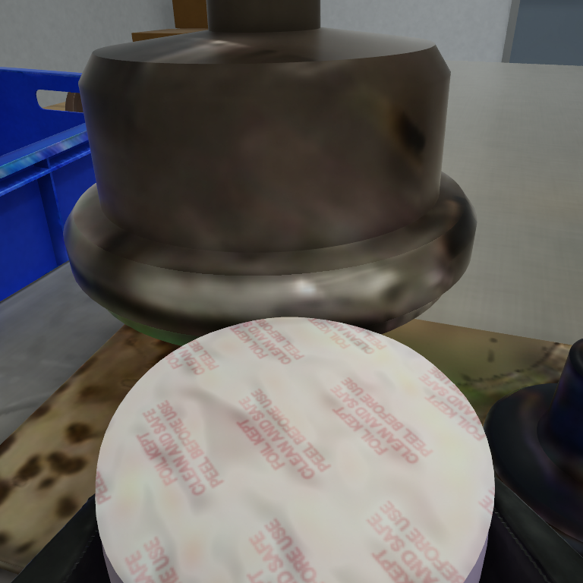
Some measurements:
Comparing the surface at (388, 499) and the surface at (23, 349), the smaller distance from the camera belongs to the surface at (388, 499).
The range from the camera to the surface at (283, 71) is 0.109 m.
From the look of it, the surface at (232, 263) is 0.121 m from the camera.
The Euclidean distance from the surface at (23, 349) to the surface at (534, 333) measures 0.274 m.
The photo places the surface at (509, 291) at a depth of 0.324 m.
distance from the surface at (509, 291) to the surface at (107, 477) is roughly 0.298 m
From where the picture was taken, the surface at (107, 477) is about 0.077 m away.
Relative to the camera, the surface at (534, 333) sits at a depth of 0.283 m.
